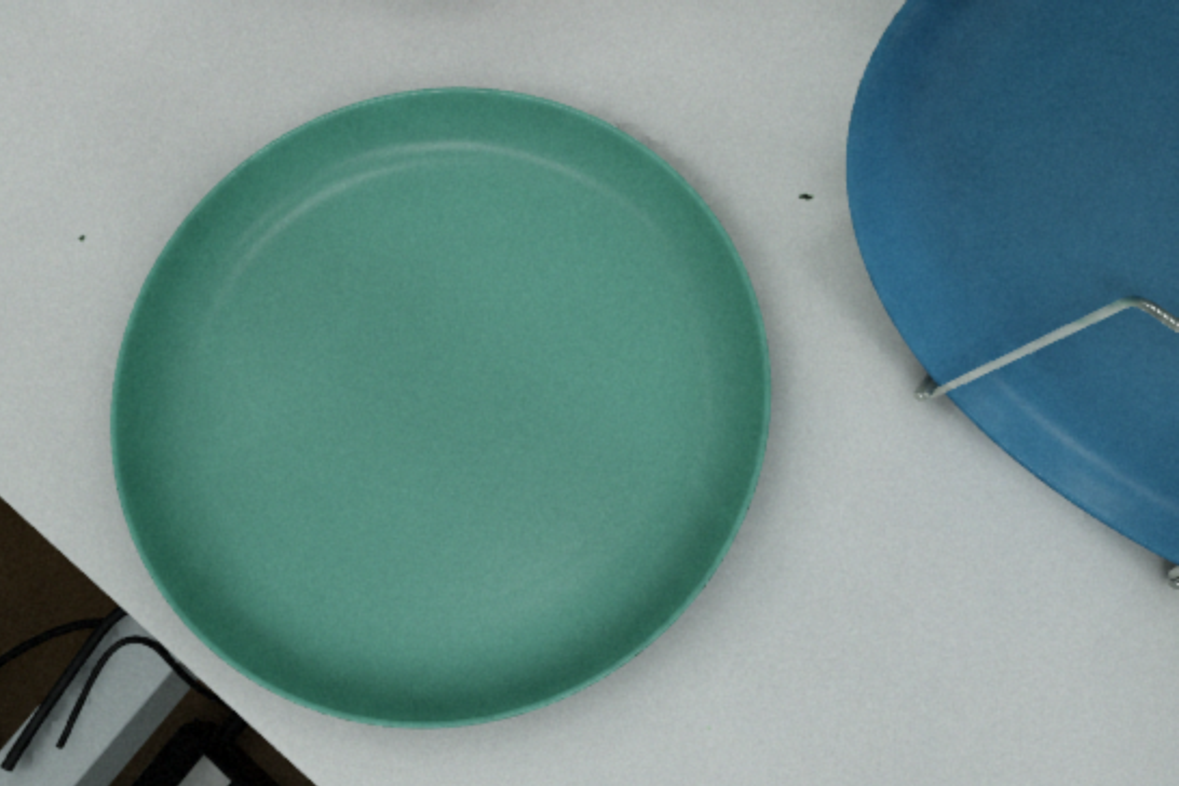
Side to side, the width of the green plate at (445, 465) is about 20.1 cm.
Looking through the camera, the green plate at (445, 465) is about 30.1 cm away.
